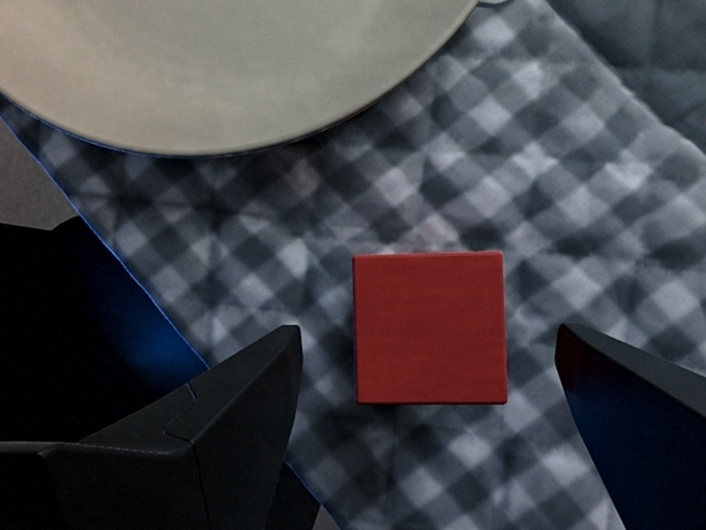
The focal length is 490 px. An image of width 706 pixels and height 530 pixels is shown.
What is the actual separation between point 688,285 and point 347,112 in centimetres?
11.8

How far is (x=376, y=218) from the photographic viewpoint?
162mm

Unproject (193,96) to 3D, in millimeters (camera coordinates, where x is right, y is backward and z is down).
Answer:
(-53, -162, -56)

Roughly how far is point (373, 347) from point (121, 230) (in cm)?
10.9

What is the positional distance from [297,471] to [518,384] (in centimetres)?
7.8

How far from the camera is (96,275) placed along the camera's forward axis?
2.351ft

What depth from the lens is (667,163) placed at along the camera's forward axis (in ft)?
0.505

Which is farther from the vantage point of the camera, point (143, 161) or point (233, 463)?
point (143, 161)

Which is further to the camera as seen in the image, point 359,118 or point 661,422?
point 359,118

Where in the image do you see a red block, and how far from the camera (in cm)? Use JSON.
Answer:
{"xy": [438, 345], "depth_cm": 10.3}

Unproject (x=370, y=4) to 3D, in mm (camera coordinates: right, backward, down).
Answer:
(6, -161, -86)

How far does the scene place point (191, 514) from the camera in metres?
0.062

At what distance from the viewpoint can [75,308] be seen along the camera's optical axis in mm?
717

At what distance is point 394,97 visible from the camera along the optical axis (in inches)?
6.38

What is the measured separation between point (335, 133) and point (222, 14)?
56mm

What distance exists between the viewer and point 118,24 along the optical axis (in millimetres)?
169

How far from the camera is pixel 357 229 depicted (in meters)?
0.163

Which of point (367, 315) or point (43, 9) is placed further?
point (43, 9)
